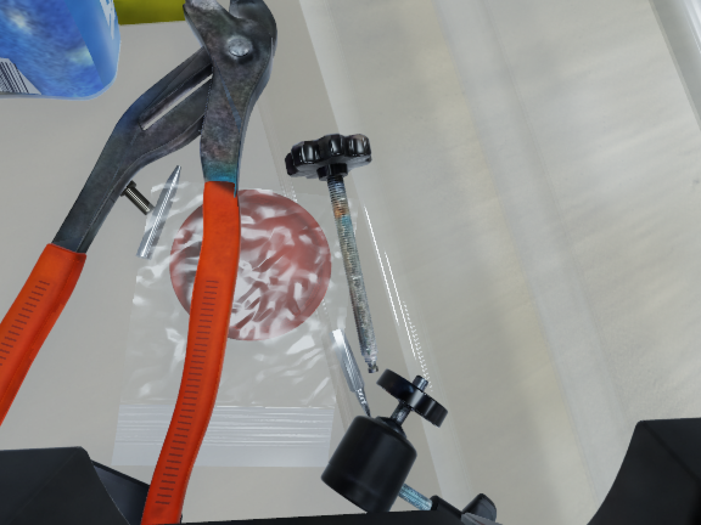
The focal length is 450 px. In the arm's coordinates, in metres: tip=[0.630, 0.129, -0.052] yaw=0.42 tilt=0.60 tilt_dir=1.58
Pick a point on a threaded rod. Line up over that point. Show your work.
Threaded rod: at (321, 157)
Going straight down, the gripper lands at: (361, 507)
Gap right in the image ≈ -0.016 m
Gap up in the image ≈ 0.130 m
Image right, in the arm's axes = (cos(yaw), sin(yaw)) = (cos(0.42), sin(0.42)) = (0.913, 0.408)
Image up, in the arm's axes = (-sin(yaw), cos(yaw)) = (-0.408, 0.913)
Move = gap right × image right + gap up × image up = -0.016 × (0.913, 0.408) + 0.130 × (-0.408, 0.913) = (-0.068, 0.112) m
New position = tip + move = (0.630, 0.129) + (-0.068, 0.112) = (0.562, 0.241) m
Distance to move = √((-0.068)² + 0.112²) = 0.131 m
Lined up to begin with (within 0.02 m)? 0.131 ≥ 0.02, so no
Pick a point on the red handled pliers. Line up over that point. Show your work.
Red handled pliers: at (242, 62)
Going straight down, the gripper lands at: (361, 507)
Gap right in the image ≈ -0.047 m
Gap up in the image ≈ 0.177 m
Image right, in the arm's axes = (cos(yaw), sin(yaw)) = (cos(0.42), sin(0.42)) = (0.913, 0.408)
Image up, in the arm's axes = (-sin(yaw), cos(yaw)) = (-0.408, 0.913)
Move = gap right × image right + gap up × image up = -0.047 × (0.913, 0.408) + 0.177 × (-0.408, 0.913) = (-0.115, 0.142) m
New position = tip + move = (0.630, 0.129) + (-0.115, 0.142) = (0.515, 0.271) m
Distance to move = √((-0.115)² + 0.142²) = 0.183 m
Lined up to begin with (within 0.02 m)? 0.183 ≥ 0.02, so no
